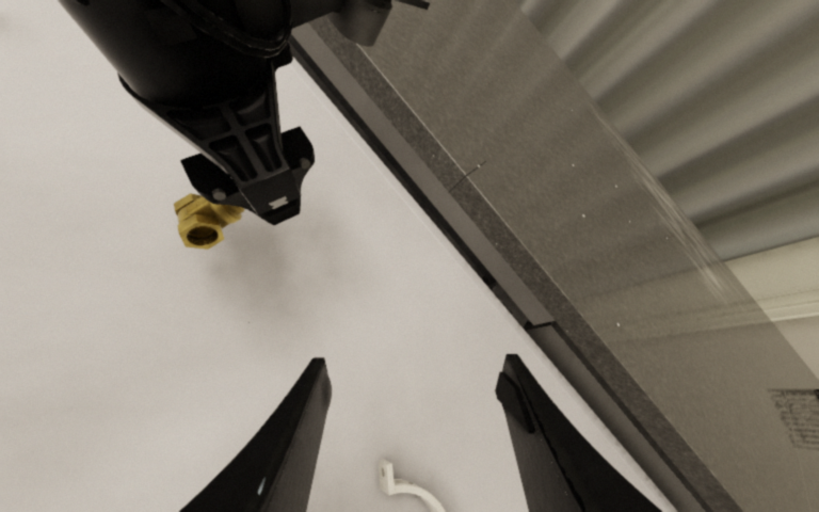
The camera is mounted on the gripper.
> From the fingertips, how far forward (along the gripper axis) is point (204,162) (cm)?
Estimated 5.7 cm.
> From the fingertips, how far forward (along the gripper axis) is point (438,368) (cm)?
Estimated 13.5 cm.
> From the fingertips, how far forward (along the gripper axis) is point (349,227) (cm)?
Estimated 22.9 cm.
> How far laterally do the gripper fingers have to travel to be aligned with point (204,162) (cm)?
For point (204,162): 9.6 cm left.
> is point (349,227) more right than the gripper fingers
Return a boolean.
false
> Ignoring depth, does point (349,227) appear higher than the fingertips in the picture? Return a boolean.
True.
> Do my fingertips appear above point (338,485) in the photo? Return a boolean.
True.
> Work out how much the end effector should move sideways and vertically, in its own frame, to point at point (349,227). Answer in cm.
It's 7.3 cm left and 4.4 cm down in the gripper's frame.
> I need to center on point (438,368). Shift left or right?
I'd say right.
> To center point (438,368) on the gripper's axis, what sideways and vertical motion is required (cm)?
To center point (438,368) on the tool axis, the gripper moves 3.0 cm right and 17.2 cm down.
